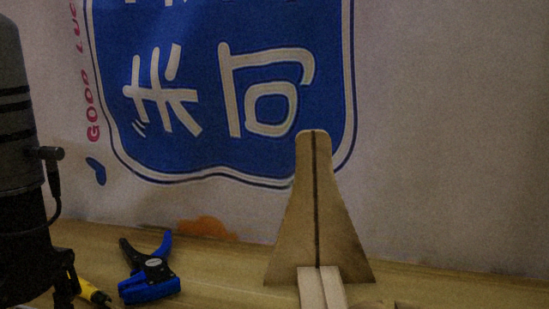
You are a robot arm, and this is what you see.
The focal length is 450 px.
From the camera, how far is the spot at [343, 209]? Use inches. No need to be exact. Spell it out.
twenty-one inches

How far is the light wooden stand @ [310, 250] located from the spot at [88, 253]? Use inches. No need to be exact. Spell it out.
thirteen inches

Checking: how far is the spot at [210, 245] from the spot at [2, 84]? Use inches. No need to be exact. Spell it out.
sixteen inches

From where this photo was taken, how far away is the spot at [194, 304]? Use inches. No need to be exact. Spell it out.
twenty inches

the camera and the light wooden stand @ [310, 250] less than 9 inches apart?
no

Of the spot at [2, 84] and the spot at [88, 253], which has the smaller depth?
the spot at [2, 84]

